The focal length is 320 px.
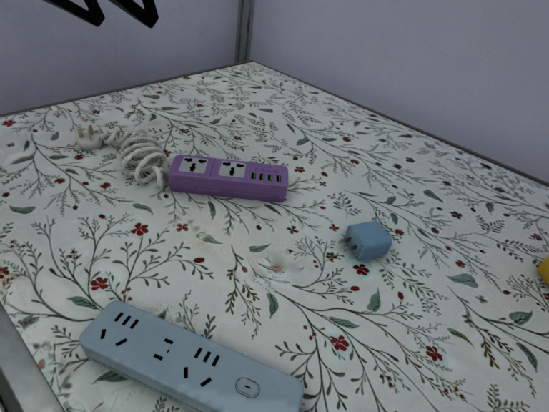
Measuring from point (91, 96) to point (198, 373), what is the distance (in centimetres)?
57.0

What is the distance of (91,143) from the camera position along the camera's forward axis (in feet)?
1.531

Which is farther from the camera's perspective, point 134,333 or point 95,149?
point 95,149

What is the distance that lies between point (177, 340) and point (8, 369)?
0.477 feet

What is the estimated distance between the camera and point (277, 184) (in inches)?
16.39

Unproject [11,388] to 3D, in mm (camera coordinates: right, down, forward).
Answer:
(-207, 143, 255)

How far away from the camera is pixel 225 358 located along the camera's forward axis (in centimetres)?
24.5

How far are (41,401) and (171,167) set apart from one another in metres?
0.264

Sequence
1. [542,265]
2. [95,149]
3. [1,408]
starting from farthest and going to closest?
1. [95,149]
2. [542,265]
3. [1,408]

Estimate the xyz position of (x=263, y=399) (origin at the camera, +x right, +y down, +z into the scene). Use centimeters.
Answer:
(-0.8, 13.6, 22.7)

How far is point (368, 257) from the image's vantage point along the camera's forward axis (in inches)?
14.53

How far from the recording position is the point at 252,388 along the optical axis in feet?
0.757

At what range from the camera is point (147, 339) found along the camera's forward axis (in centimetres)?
24.9

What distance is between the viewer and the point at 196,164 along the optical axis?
427 mm

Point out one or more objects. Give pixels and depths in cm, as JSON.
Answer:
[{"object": "blue-grey power strip", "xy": [167, 344], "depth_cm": 24.8}, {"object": "purple power strip", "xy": [229, 176], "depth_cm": 41.6}, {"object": "light blue plug", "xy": [358, 238], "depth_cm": 36.3}]

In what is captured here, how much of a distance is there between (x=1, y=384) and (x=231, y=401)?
195 mm

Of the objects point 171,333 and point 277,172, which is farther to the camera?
point 277,172

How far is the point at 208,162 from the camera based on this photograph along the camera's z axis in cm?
43.5
